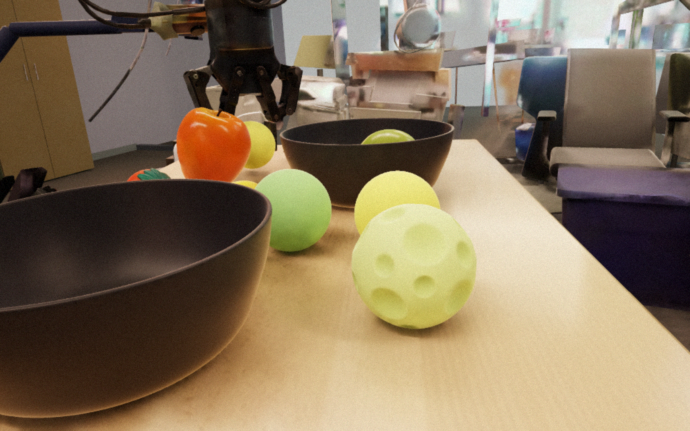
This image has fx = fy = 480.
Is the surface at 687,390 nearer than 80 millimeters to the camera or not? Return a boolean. False
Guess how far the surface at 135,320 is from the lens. 169 millimeters.
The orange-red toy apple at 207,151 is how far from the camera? 479 millimeters.
